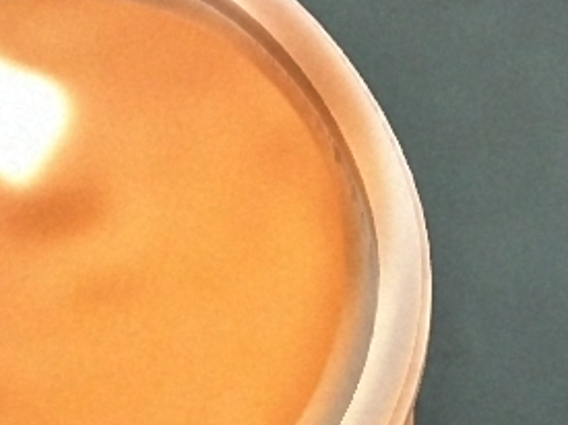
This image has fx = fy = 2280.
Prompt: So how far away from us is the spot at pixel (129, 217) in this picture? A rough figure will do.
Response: 27 cm

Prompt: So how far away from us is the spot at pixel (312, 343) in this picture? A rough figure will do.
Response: 27 cm

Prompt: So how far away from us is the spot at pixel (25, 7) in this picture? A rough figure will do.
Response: 28 cm

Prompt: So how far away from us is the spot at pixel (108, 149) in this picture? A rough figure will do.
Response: 28 cm

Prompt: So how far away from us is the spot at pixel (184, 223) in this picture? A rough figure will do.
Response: 27 cm

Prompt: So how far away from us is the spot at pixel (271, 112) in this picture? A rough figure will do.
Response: 28 cm

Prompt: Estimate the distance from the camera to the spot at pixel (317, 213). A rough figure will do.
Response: 27 cm

